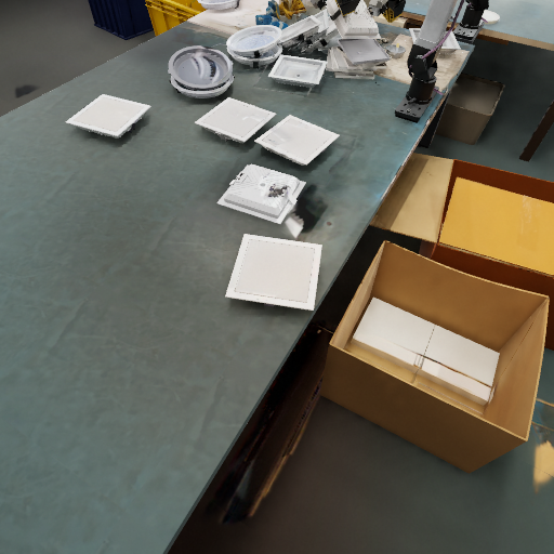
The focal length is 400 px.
> what's the real distance the cardboard box at (x=368, y=385) to the square light at (x=279, y=189)
(in cm)
48.2 centimetres
> Give me the range from the camera to the square light at (x=279, y=189). (in cm)
83.9 centimetres
> In this image, which is closer: the cardboard box at (x=368, y=385) or the round housing at (x=195, y=62)?
the cardboard box
> Camera distance of the white square panel at (x=286, y=278), in cm?
68.0 centimetres
> Roughly how far is the white square panel at (x=286, y=278) from the round housing at (x=195, y=62) in the actual scene, in cm?
79.4 centimetres
> What depth would a depth sensor at the camera report for the white rectangular block at (x=416, y=334), in cm?
115.9 centimetres
> If you measured straight from the white rectangular block at (x=416, y=334) to point (x=260, y=264) with a ruler, what would you get, in cm?
66.3 centimetres
